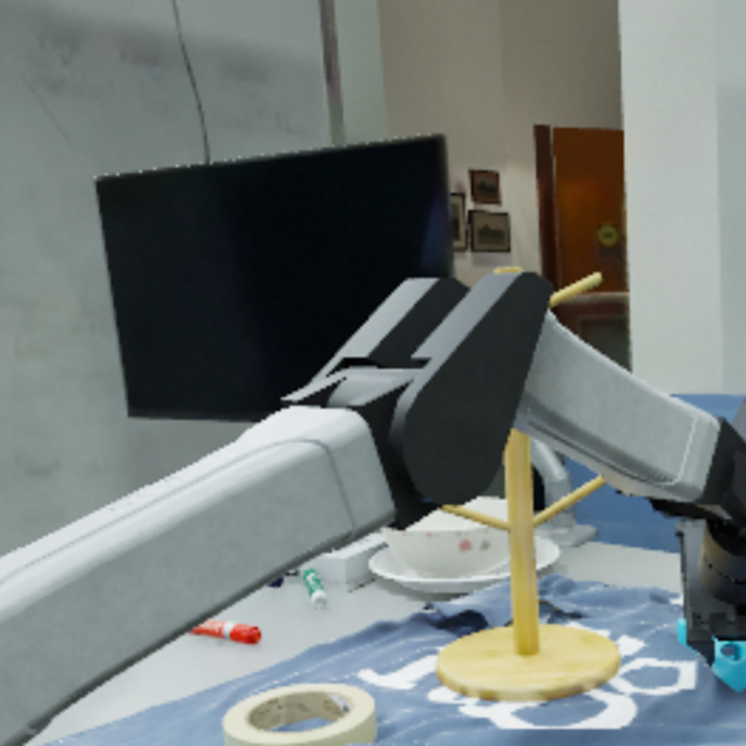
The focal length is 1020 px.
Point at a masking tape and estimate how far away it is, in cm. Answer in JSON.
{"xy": [350, 713], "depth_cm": 76.2}
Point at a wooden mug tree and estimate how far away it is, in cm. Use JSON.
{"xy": [469, 667], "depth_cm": 87.7}
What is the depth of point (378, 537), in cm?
130.7
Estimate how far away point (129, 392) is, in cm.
163.8
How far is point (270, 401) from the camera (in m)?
1.480
